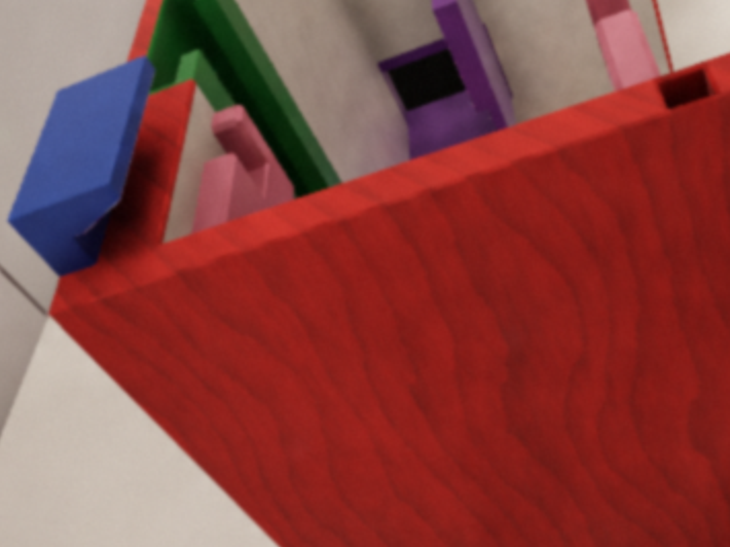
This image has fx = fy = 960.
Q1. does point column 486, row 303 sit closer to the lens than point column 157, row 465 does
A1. Yep

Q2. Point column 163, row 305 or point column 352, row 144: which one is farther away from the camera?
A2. point column 352, row 144

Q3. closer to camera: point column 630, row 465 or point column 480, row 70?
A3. point column 630, row 465

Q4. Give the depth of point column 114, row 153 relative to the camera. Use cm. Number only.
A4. 10.9

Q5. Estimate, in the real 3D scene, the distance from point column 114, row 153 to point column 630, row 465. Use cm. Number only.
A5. 8.1

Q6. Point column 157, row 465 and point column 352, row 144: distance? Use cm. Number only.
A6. 24.9

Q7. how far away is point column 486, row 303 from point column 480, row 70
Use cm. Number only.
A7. 12.1

